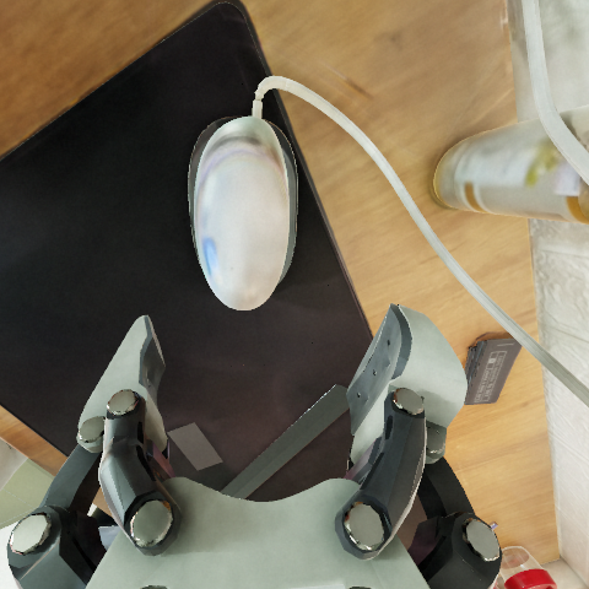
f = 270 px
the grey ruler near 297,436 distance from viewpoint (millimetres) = 334
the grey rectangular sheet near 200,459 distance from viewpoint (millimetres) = 326
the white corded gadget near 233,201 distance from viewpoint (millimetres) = 127
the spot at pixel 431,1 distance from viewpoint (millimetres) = 221
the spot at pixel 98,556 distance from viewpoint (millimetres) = 55
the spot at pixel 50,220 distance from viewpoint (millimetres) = 215
